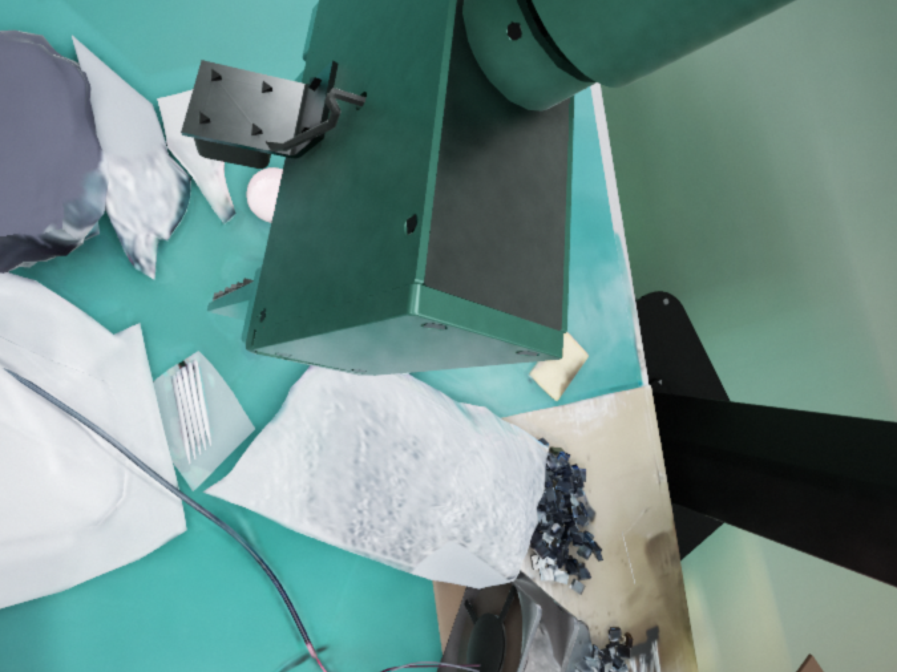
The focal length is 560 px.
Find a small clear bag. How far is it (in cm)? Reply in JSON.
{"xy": [210, 426], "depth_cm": 48.8}
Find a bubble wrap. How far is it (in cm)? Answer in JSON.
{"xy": [376, 457], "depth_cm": 49.0}
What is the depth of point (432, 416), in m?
0.503
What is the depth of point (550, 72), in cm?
12.1
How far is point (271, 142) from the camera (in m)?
0.175
